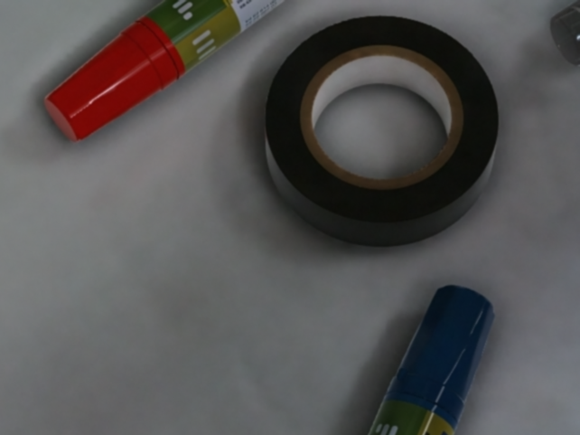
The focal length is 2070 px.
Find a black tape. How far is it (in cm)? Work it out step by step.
Pixel: (439, 198)
Opposite edges: (264, 131), (498, 131)
Size in pixels = 498 - 264 = 234 px
Actual size ≈ 6.1 cm
Distance = focal length × actual size / size in pixels = 2070 × 6.1 / 234 = 54.0 cm
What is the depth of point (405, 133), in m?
0.56
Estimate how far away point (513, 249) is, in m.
0.55
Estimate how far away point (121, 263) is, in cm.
55.0
